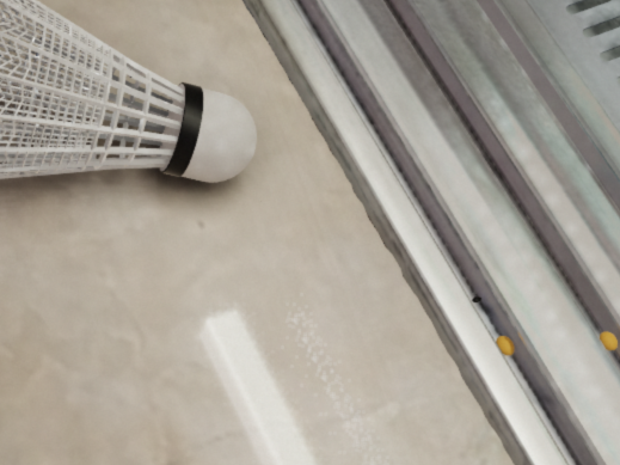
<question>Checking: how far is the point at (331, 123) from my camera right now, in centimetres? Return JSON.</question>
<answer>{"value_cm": 40.3}</answer>
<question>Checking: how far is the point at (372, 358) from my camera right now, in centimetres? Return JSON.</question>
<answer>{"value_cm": 36.0}</answer>
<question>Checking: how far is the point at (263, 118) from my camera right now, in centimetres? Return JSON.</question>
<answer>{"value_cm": 39.9}</answer>
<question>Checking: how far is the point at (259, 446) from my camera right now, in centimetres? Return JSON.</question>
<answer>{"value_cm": 33.9}</answer>
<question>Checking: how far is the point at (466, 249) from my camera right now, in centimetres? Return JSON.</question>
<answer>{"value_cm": 38.8}</answer>
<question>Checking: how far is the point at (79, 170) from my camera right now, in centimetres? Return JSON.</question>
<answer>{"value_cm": 36.3}</answer>
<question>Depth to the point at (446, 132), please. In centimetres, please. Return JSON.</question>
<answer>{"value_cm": 40.9}</answer>
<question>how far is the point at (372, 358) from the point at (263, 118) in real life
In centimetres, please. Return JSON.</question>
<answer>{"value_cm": 8.6}</answer>
